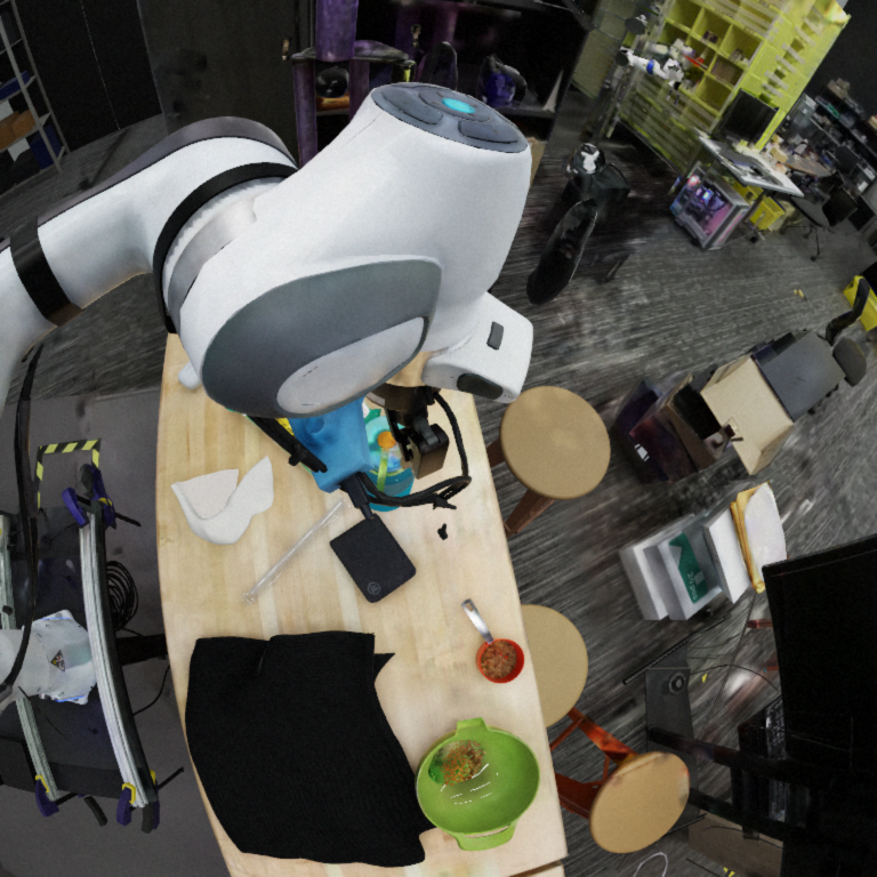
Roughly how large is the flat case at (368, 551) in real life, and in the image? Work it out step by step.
Actual size ≈ 12.0 cm
Edge pixels: (351, 527), (395, 589)
Size in pixels = sqrt((395 - 351)^2 + (589 - 527)^2) = 76 px
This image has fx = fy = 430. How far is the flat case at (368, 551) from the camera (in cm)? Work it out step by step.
Distance = focal length * actual size / size in pixels = 430 * 12.0 / 76 = 67.9 cm
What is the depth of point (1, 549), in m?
0.536
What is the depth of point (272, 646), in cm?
54.1
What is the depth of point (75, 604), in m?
0.572
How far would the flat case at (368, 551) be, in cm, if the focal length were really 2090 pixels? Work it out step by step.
Distance = focal length * actual size / size in pixels = 2090 * 12.0 / 76 = 330.0 cm
